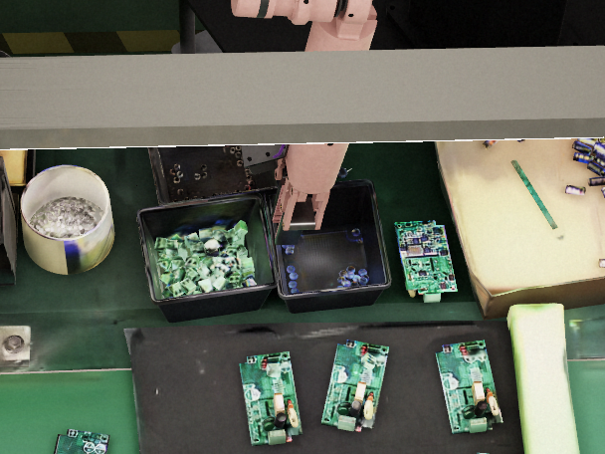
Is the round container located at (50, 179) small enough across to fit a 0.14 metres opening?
Yes
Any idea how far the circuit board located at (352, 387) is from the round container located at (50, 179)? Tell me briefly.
That's roughly 0.3 metres.
